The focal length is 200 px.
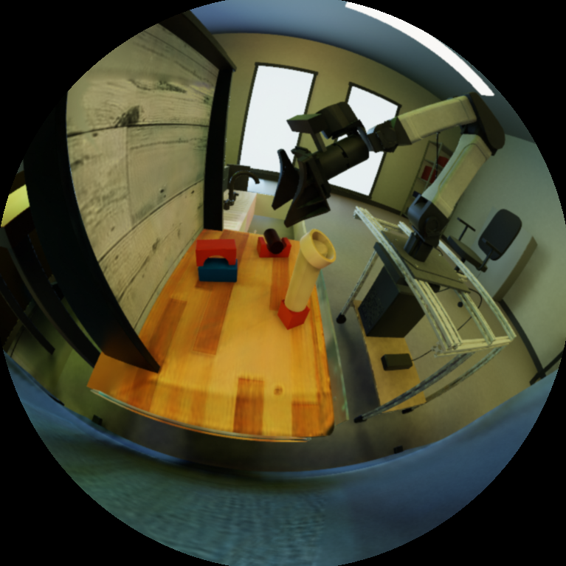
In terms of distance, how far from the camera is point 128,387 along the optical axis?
151mm

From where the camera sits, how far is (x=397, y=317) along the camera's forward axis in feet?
2.197

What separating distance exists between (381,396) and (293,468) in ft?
1.297

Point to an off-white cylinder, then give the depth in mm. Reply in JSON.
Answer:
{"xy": [296, 297], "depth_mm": 232}

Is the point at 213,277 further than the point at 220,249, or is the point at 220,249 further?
the point at 213,277

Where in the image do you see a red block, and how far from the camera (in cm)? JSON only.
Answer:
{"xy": [209, 248], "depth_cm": 26.8}

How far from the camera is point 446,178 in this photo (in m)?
0.258

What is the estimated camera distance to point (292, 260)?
0.391m

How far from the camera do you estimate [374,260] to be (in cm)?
74.7

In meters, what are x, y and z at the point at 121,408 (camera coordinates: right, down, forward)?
(-0.600, 0.466, 0.457)

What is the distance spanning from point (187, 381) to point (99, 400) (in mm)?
745

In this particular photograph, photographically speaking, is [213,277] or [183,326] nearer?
[183,326]

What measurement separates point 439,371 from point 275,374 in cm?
40.4

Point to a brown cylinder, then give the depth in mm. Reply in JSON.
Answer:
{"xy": [271, 239], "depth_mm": 366}

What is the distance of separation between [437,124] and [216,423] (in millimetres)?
546

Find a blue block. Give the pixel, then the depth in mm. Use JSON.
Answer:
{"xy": [219, 269], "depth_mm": 288}

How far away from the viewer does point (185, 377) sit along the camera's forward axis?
0.602 ft

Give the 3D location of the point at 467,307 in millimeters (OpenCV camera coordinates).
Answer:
(438, 58, 325)

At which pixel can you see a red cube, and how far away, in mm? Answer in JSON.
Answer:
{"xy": [291, 317], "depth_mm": 247}

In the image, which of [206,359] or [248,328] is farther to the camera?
[248,328]

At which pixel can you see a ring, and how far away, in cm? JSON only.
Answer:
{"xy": [311, 253], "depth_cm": 18.6}

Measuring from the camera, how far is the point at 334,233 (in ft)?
6.199

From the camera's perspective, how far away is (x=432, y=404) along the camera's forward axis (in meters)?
0.683
